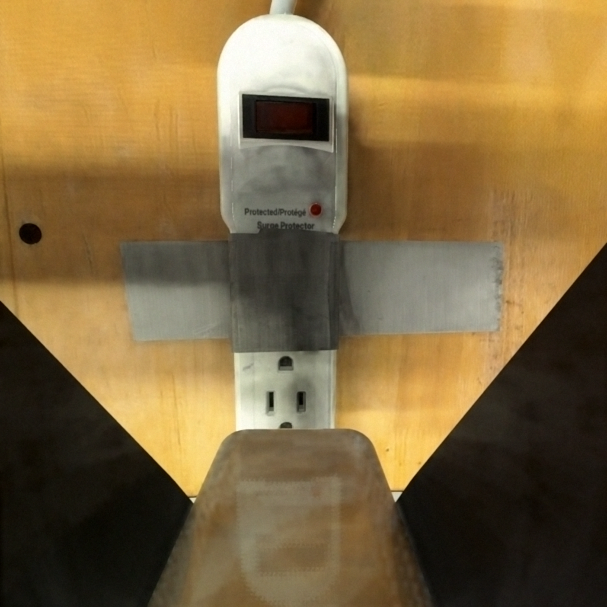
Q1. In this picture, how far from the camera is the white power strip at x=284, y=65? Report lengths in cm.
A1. 9.7 cm

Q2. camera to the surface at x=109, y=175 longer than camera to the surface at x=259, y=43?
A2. Yep

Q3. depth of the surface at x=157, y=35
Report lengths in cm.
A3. 12.2 cm

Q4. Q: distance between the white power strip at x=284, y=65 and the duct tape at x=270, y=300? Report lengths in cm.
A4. 8.4 cm

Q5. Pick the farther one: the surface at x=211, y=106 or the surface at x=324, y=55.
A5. The surface at x=211, y=106

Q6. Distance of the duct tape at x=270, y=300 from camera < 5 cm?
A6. Nope

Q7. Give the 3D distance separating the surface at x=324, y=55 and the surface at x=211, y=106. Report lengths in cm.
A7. 5.6 cm

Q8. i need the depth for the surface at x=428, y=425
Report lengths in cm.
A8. 15.1 cm

